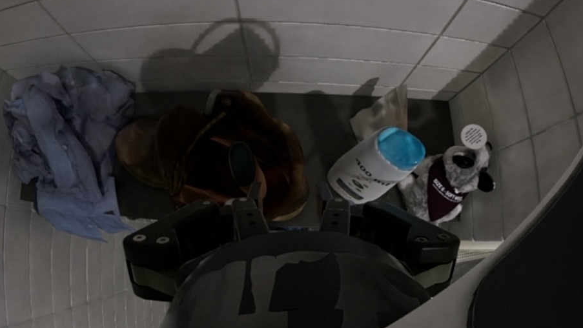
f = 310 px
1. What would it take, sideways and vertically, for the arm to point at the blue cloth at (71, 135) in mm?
301 mm left / 19 mm up
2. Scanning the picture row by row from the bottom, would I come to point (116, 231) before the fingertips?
yes
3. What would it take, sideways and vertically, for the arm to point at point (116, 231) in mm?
303 mm left / 169 mm down
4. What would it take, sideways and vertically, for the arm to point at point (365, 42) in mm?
92 mm right / 130 mm up
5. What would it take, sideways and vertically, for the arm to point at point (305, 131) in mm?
31 mm right / 10 mm up
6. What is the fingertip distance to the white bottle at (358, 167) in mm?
approx. 127 mm
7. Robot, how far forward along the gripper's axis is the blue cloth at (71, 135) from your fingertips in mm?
approx. 167 mm
